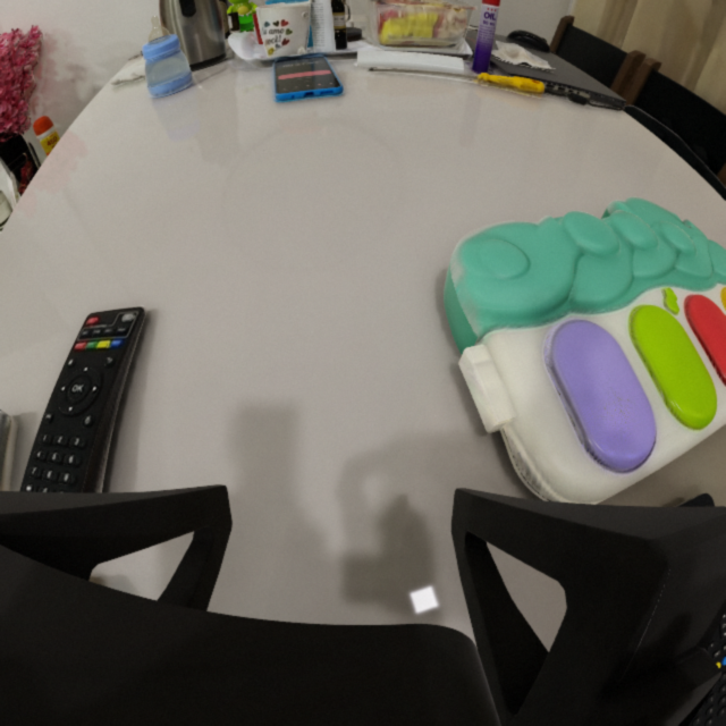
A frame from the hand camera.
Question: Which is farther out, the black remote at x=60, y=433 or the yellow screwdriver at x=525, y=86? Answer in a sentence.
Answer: The more distant is the yellow screwdriver.

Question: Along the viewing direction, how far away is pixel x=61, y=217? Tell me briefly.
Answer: 26.2 centimeters from the camera.

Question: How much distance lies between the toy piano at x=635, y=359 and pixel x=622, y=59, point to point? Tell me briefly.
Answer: 110.1 centimeters

